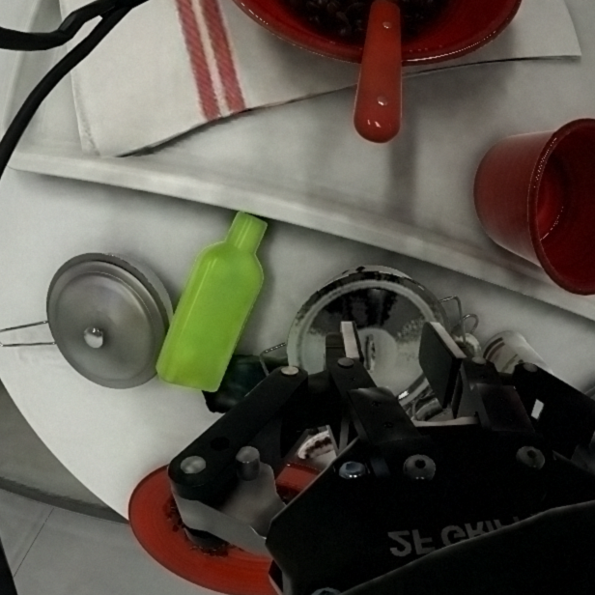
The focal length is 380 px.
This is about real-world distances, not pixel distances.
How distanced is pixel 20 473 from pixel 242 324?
0.839m

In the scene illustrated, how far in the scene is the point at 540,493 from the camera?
5.8cm

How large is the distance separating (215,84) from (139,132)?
0.178ft

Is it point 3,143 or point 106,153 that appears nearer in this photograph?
point 3,143

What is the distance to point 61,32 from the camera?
0.076 meters

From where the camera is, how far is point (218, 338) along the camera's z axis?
0.738 ft

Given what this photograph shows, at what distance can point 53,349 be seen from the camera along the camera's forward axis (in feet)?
0.895

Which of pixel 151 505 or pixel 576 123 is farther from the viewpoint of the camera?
pixel 151 505

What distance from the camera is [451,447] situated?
82 mm

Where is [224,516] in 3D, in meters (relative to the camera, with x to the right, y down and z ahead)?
(-0.016, 0.046, 0.069)

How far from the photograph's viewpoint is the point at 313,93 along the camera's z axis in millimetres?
200

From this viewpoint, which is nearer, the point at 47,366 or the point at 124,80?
the point at 124,80

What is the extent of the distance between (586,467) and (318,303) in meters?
0.160

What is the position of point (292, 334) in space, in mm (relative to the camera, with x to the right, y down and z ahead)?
(-3, 22, 218)

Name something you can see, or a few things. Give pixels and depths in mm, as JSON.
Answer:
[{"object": "red mug", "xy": [589, 214], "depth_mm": 190}, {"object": "red handled spoon", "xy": [375, 112], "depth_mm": 126}, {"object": "steel lidded pot", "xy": [131, 267], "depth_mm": 219}]

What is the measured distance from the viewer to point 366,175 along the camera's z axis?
220mm

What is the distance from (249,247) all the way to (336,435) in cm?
13.4

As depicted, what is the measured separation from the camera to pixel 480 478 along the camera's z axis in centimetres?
7.0
